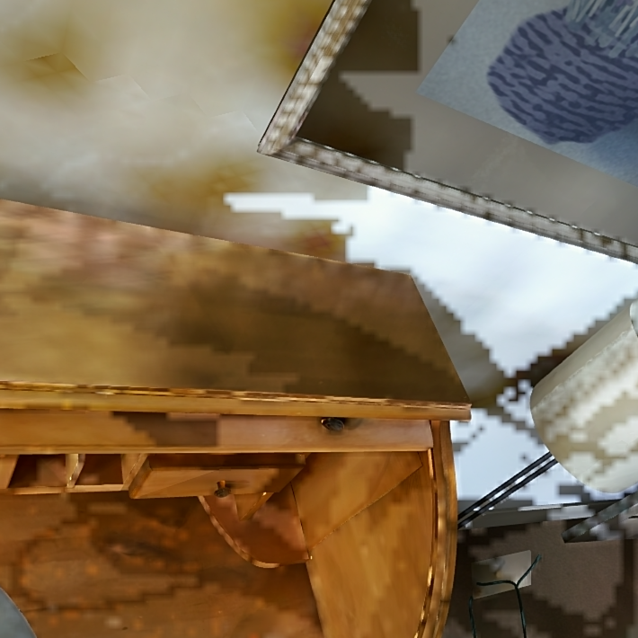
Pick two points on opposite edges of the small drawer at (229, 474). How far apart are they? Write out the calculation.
Real span ~ 21.2 cm
Opposite edges: (134, 476), (296, 474)
Apparent span = sqrt((296 - 134)**2 + (476 - 474)**2) = 162 px
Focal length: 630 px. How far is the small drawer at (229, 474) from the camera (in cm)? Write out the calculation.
Distance from the camera = focal length * real span / apparent span = 630 * 21.2 / 162 = 82.4 cm
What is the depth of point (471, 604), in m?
2.062
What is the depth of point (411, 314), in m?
0.852
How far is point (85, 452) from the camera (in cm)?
57.8
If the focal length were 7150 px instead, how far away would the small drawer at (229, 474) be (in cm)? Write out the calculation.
Distance from the camera = focal length * real span / apparent span = 7150 * 21.2 / 162 = 935.7 cm
